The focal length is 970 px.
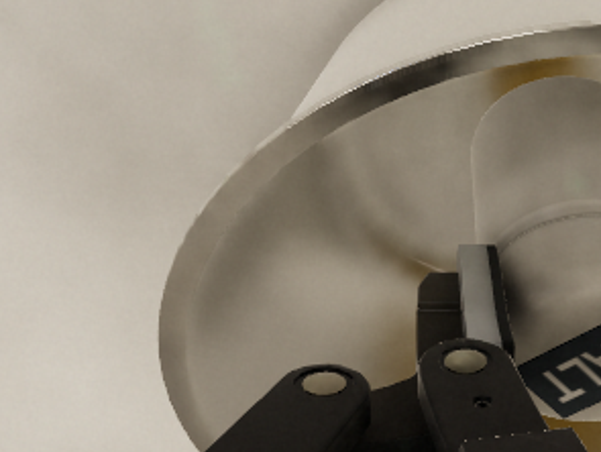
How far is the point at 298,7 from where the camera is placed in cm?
21.8

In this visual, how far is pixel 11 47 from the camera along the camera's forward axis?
0.758 ft

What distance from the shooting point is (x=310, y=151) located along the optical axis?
0.231m

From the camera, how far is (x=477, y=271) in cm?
15.3

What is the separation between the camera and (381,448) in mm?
118

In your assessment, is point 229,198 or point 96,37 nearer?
point 229,198

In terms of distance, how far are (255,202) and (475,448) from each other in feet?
0.336

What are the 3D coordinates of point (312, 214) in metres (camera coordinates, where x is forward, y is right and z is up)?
(0.237, 0.003, 0.003)

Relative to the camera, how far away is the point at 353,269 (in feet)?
0.818

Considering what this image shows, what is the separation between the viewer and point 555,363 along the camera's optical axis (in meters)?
0.155

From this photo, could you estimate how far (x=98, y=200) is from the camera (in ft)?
0.857

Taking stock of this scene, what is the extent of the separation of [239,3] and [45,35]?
4.6 centimetres

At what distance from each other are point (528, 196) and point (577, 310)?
2.5 centimetres

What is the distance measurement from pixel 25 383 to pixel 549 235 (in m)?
0.208

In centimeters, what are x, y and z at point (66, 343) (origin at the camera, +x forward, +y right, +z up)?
(30.1, -6.9, -3.5)
